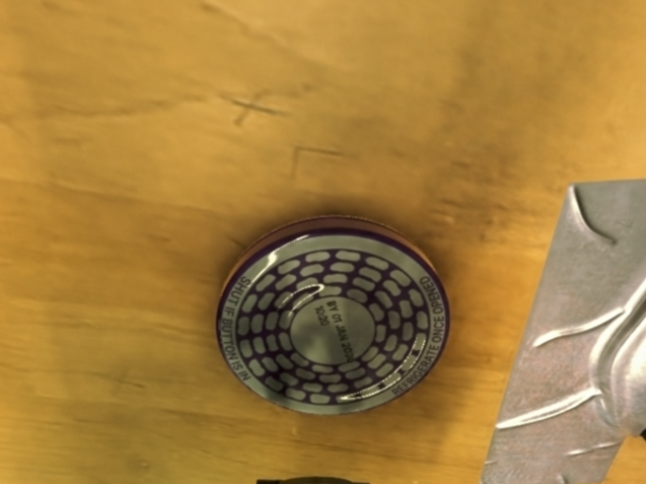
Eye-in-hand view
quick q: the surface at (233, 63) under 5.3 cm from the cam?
no
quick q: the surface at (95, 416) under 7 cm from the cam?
no
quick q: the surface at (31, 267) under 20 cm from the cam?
yes
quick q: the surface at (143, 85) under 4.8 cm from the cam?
no
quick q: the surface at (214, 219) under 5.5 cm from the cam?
no
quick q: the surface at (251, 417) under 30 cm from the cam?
yes
